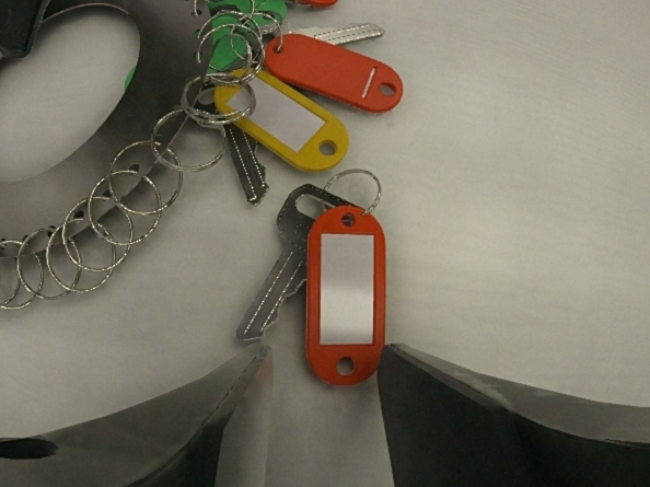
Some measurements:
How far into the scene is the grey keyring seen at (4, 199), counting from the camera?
4 in
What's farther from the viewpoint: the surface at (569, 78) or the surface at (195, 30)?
the surface at (569, 78)
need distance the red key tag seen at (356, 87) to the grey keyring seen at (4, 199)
5 in
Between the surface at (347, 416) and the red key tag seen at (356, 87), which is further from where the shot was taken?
the red key tag seen at (356, 87)
